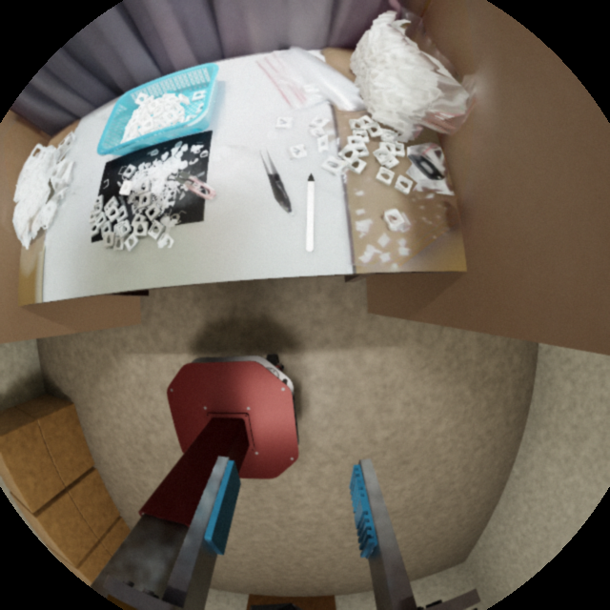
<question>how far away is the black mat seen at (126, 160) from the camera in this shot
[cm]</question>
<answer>approx. 38.6 centimeters</answer>
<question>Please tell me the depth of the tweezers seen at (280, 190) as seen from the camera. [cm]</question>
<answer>approx. 38.3 centimeters</answer>
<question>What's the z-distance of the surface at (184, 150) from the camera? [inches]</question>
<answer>approx. 15.1 inches</answer>
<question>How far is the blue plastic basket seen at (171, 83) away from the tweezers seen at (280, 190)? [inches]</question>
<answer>approx. 17.1 inches</answer>
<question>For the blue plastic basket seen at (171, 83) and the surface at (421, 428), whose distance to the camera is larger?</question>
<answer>the surface at (421, 428)</answer>
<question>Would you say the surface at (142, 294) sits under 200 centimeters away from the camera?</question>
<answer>yep</answer>
